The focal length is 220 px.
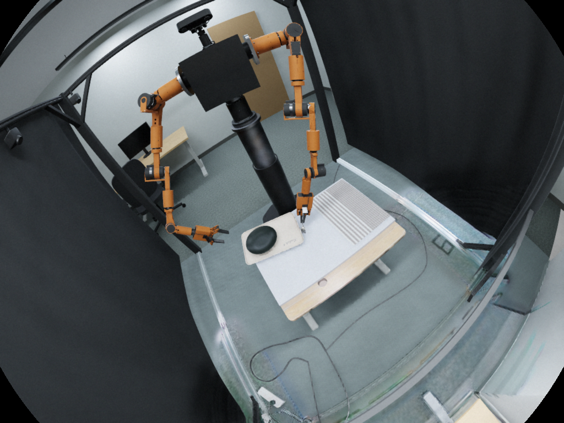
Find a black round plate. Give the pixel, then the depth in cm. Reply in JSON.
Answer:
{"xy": [259, 238], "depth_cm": 137.8}

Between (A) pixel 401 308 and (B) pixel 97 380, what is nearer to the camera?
(B) pixel 97 380

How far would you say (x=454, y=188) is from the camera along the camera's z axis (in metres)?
1.36

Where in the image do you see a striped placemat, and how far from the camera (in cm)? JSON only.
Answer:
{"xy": [340, 205], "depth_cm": 134.7}

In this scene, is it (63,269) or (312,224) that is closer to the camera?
(63,269)

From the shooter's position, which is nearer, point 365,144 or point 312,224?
point 312,224

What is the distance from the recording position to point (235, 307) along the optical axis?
5.871 feet

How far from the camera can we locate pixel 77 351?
0.45 m

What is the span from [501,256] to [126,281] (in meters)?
2.48

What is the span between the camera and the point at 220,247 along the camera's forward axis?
229.4 centimetres

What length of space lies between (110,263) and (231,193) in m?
1.93

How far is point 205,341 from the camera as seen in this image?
1643 millimetres

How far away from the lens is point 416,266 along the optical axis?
1.49 meters

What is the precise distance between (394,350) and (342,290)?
620 mm

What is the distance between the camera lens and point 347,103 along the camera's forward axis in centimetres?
196.6

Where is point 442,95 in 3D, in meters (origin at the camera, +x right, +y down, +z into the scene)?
(0.984, -0.717, 0.982)

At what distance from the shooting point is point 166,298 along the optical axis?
1.45 m

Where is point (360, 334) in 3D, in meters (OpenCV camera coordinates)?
(0.554, 0.870, 1.334)

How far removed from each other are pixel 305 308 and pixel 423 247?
118.6cm
